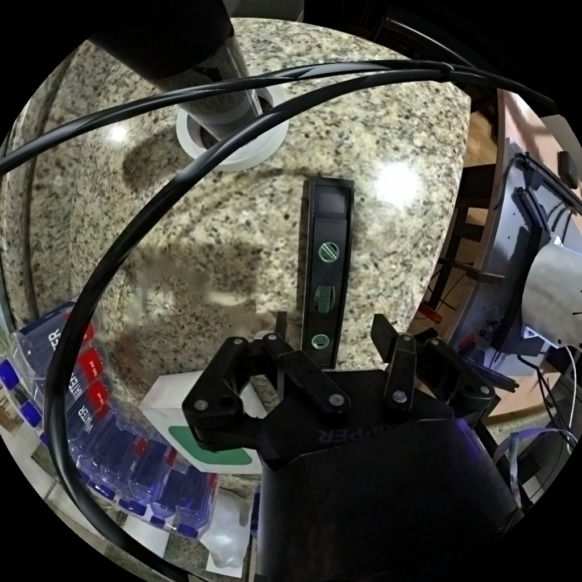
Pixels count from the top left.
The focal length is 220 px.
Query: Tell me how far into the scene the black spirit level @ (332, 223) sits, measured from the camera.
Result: 0.186 m, roughly.
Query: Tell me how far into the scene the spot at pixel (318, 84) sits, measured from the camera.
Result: 0.151 m, roughly.
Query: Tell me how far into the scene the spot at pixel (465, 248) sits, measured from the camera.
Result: 1.026 m, roughly.
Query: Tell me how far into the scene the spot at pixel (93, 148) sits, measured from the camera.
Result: 0.162 m, roughly.
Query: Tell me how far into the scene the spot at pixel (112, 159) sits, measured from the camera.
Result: 0.171 m, roughly.
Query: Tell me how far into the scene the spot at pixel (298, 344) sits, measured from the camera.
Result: 0.244 m, roughly.
